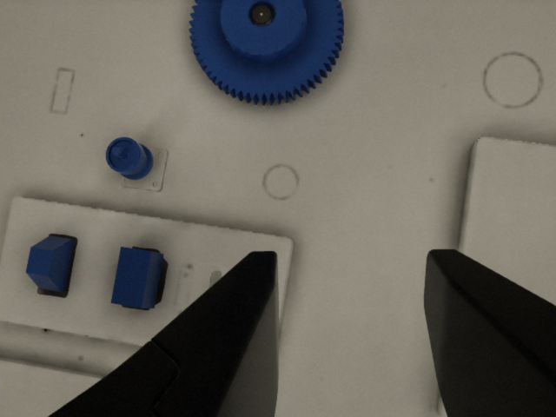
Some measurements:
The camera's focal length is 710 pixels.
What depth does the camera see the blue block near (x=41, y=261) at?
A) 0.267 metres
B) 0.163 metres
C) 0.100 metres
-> A
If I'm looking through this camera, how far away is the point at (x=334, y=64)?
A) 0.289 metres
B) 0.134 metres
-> A
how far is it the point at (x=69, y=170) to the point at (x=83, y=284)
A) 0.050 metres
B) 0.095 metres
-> A
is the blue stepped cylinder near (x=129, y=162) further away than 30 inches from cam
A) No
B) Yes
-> A
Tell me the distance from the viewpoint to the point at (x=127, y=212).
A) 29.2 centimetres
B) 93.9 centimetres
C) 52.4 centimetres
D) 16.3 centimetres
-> A
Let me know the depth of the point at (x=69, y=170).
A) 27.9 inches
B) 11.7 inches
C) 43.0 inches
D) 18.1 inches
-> B
